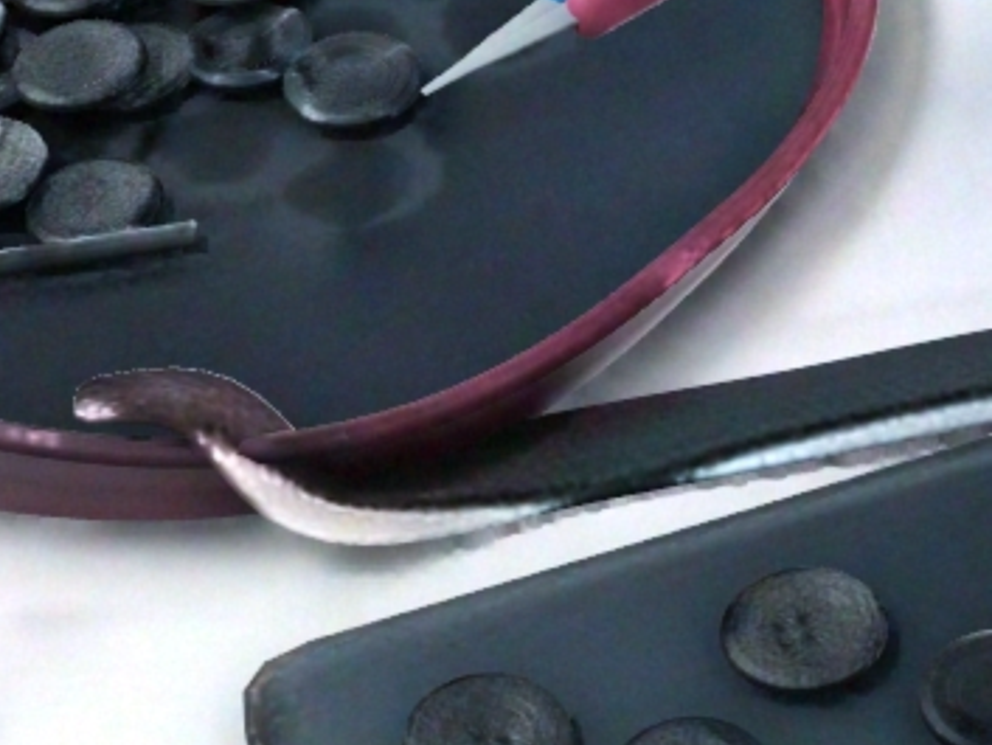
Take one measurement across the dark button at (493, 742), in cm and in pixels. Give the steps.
Real size ≈ 2.5 cm
Edges: (401, 742), (573, 742)
Size in pixels = 573 - 401 = 172 px
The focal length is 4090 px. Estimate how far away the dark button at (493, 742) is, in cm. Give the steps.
Distance from the camera = focal length × real size / size in pixels = 4090 × 2.5 / 172 = 59.4 cm
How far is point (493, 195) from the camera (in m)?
0.703
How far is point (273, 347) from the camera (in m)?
0.685
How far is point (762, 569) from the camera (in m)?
0.622
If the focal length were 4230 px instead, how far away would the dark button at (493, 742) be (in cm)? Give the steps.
Distance from the camera = focal length × real size / size in pixels = 4230 × 2.5 / 172 = 61.5 cm
